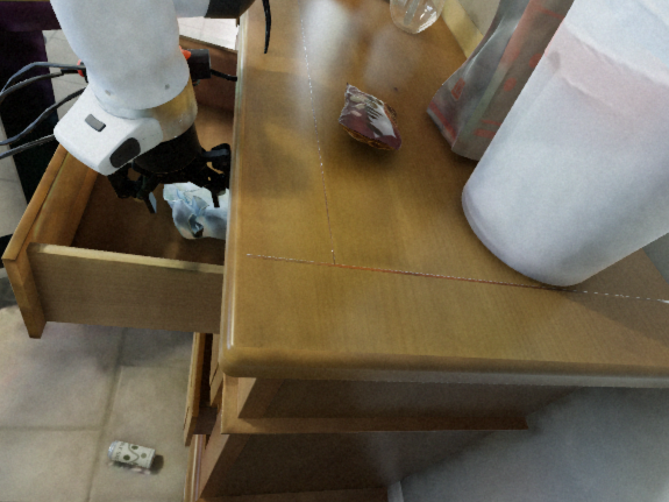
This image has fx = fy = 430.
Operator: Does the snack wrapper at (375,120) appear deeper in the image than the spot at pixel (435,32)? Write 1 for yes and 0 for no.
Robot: 0
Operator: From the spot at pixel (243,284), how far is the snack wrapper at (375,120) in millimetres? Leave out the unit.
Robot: 231
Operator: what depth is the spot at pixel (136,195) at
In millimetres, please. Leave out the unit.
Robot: 521
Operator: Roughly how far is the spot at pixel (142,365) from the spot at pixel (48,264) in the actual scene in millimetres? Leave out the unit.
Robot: 765
